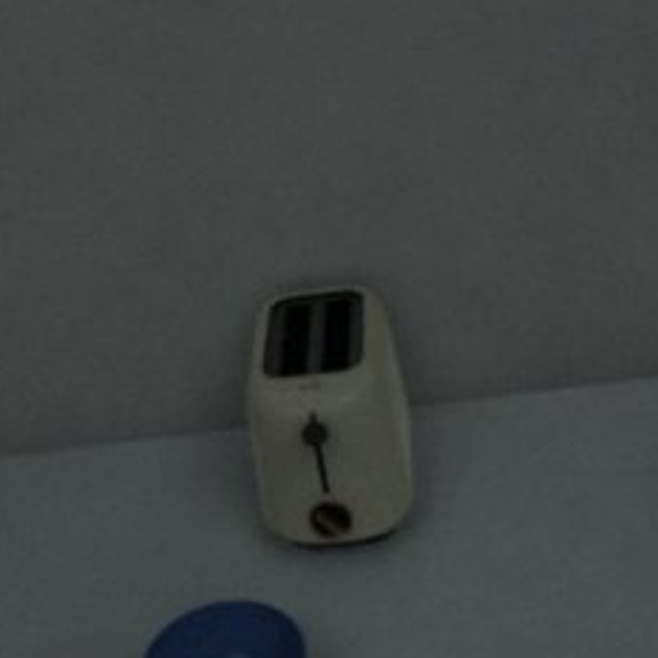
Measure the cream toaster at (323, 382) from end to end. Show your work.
Actual size ≈ 24.6 cm
Opposite edges: (312, 289), (344, 546)
Size in the image = sqrt((344 - 312)^2 + (546 - 289)^2) = 259 px
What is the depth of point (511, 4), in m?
1.130
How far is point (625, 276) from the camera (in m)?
1.239
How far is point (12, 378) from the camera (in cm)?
137.8
